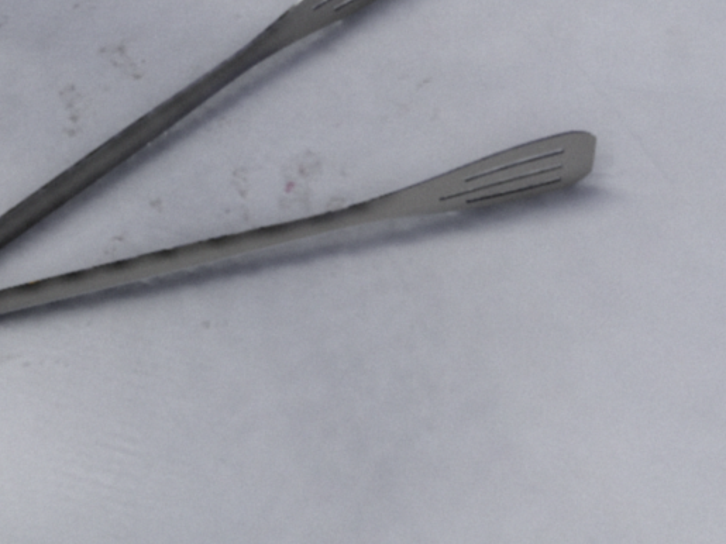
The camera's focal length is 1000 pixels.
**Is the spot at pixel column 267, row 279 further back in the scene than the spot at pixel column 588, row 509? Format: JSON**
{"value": true}

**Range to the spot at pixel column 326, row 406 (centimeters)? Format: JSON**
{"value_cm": 34.4}

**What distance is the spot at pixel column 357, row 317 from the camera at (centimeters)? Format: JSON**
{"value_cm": 36.1}

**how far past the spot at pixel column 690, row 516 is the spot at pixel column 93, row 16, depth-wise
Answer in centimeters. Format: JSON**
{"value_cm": 13.5}

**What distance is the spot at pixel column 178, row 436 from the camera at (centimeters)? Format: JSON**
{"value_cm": 34.2}

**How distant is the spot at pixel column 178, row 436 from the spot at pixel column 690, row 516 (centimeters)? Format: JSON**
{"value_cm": 16.9}

